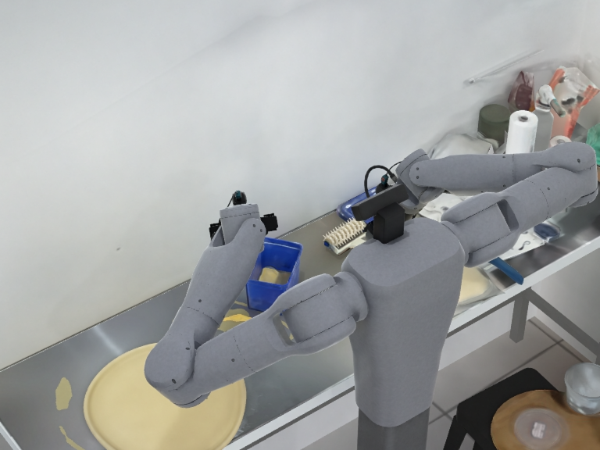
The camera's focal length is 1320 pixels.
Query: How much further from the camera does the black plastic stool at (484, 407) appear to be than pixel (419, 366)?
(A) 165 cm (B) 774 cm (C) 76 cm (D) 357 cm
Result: C
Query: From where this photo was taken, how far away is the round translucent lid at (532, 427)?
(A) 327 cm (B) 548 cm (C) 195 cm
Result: A
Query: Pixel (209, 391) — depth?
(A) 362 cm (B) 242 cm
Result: B
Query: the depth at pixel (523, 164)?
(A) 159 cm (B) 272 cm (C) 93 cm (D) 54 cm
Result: B
